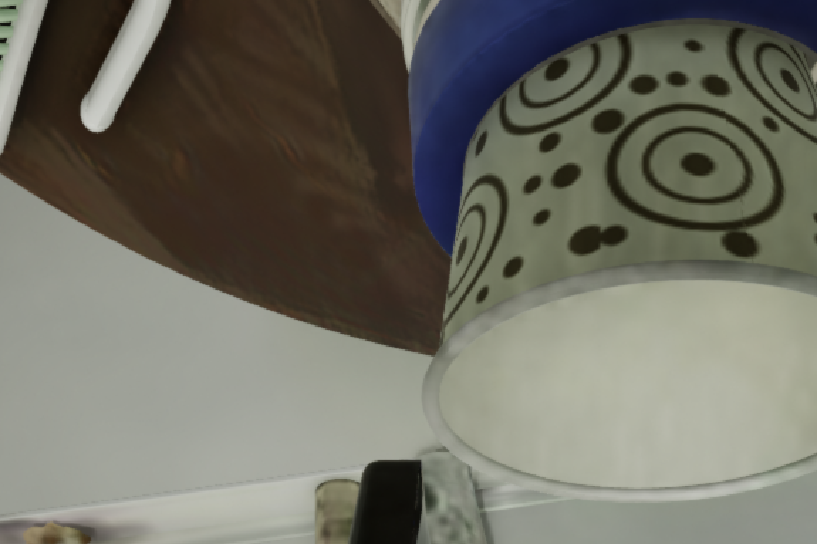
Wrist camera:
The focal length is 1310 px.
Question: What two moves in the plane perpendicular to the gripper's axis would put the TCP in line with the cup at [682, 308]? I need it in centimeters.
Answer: right by 0.6 cm, then down by 1.7 cm

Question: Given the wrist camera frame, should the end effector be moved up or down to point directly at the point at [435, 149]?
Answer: up

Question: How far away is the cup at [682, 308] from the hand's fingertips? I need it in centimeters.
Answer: around 11.9 cm

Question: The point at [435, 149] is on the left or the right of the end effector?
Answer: left

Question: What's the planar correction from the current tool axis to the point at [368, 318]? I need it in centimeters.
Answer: left by 9.2 cm, then down by 11.8 cm

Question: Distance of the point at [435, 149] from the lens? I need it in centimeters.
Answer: around 25.0 cm

